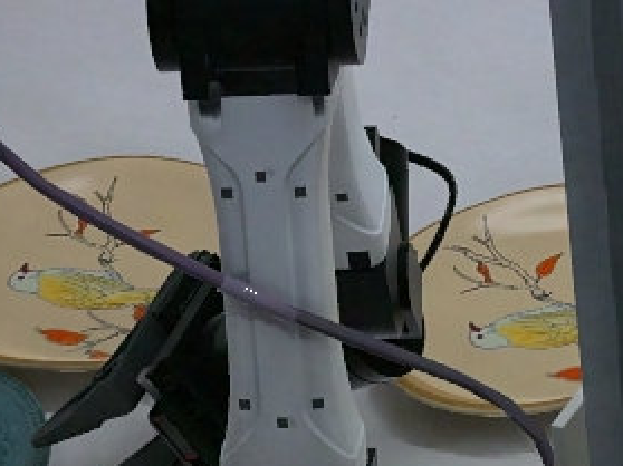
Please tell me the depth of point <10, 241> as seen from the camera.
2.98m
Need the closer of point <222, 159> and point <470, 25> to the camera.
Point <222, 159>
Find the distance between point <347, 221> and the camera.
2.56m
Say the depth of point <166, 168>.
3.01m
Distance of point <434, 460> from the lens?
2.80m
